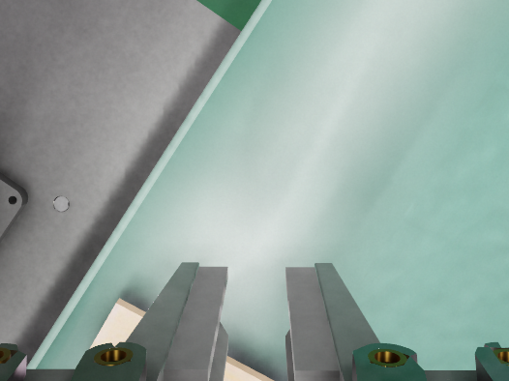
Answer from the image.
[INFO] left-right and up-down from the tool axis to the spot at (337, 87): 2.4 cm to the right, 5.6 cm up
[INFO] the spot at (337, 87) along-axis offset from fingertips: 3.7 cm
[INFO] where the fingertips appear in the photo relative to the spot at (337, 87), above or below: below
